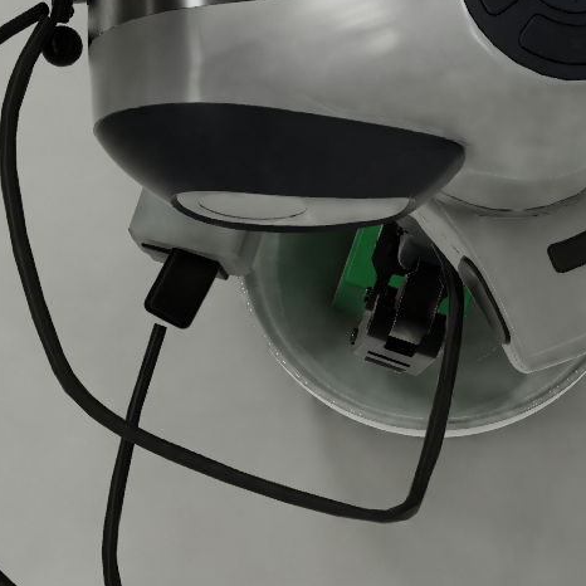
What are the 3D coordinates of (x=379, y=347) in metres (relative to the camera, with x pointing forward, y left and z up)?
(1.303, -0.030, -0.019)

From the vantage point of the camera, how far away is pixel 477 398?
1.44 metres

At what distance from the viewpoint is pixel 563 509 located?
1448 millimetres

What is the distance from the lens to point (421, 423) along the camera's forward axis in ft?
4.51

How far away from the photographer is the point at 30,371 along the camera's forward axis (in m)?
1.47

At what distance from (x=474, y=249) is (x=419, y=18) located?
142mm

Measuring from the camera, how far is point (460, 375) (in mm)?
1452

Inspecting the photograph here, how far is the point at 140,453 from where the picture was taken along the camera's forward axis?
1.46 m

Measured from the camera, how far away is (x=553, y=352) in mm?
1196

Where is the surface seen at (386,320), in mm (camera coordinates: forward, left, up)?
(1285, -32, -9)

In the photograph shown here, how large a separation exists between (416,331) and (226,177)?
208 mm

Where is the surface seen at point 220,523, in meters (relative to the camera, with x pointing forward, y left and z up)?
(1.451, 0.028, -0.090)

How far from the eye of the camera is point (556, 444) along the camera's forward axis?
1.46m

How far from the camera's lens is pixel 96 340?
1472mm
